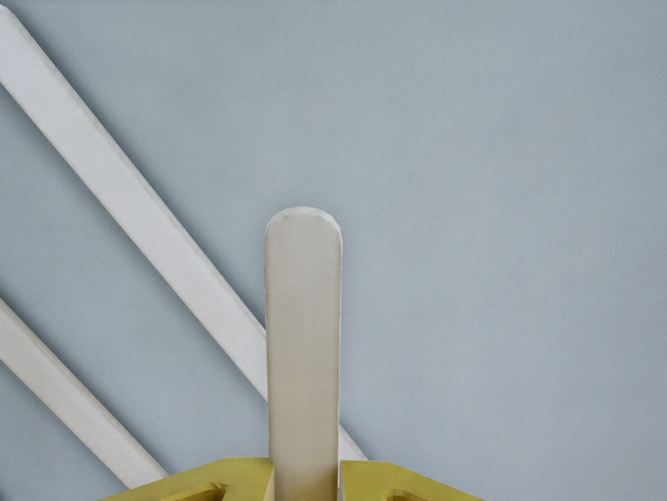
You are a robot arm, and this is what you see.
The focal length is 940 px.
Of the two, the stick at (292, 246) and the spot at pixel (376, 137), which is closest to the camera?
The closer one is the stick at (292, 246).
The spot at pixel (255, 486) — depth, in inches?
Approximately 3.3 inches.
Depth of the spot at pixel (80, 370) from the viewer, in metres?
Close to 0.135 metres.
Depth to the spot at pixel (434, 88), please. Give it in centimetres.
Estimated at 11.2 centimetres.
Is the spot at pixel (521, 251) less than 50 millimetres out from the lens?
No.
